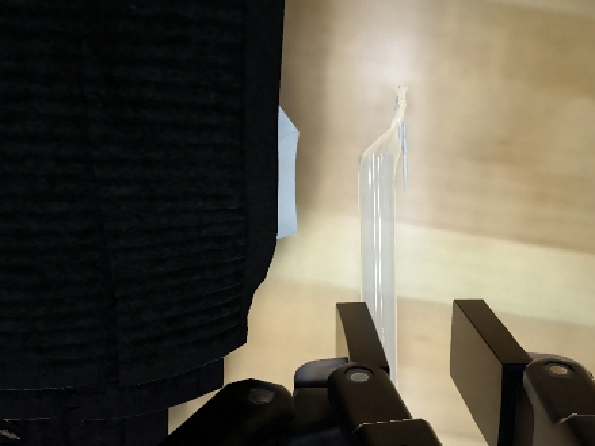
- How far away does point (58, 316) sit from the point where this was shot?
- 8.3 inches
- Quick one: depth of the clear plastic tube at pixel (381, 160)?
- 8.4 inches
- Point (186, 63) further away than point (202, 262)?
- Nope
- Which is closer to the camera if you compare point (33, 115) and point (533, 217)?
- Point (33, 115)
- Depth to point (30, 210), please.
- 7.7 inches
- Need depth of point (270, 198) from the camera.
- 8.2 inches
